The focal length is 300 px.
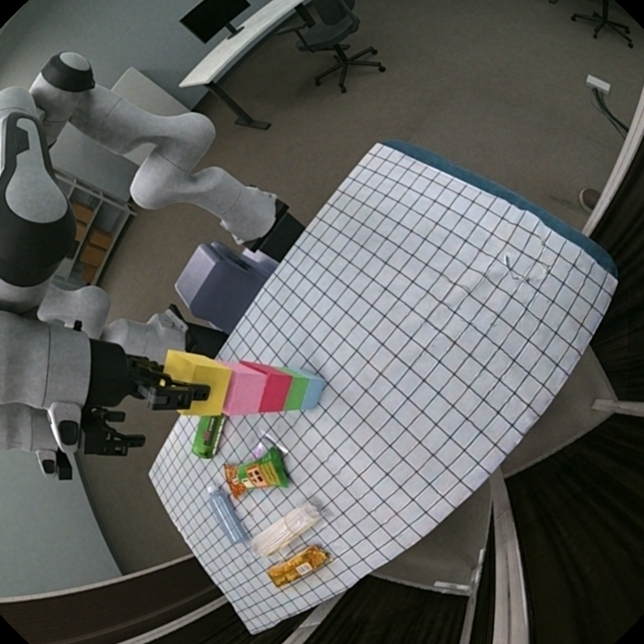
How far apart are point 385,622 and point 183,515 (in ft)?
2.557

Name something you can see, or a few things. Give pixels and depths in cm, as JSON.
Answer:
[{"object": "gold snack package", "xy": [308, 562], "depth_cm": 52.6}, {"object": "green cylindrical snack canister", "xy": [206, 423], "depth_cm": 72.0}, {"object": "translucent blue plastic bottle", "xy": [218, 508], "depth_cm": 66.4}, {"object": "green cube", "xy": [296, 388], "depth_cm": 56.3}]

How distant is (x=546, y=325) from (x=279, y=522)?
28.11 inches

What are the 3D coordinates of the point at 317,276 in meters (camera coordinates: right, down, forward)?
(-0.010, -0.110, 0.725)

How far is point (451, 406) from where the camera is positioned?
521mm

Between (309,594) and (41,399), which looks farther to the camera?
(309,594)

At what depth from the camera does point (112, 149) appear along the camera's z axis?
447 mm

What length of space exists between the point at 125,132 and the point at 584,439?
145.9 centimetres

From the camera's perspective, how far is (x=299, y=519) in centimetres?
56.5

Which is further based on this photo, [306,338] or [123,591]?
[123,591]

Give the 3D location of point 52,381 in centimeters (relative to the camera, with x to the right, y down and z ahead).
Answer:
(-24.3, 5.3, 18.9)

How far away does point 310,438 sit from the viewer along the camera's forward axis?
0.636m

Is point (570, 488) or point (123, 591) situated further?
point (123, 591)

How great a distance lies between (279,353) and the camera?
731mm

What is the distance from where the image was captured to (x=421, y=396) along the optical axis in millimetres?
553

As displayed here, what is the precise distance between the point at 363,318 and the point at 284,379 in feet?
0.755

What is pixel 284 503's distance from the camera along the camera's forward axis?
2.085 ft

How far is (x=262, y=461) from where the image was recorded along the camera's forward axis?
0.641 m
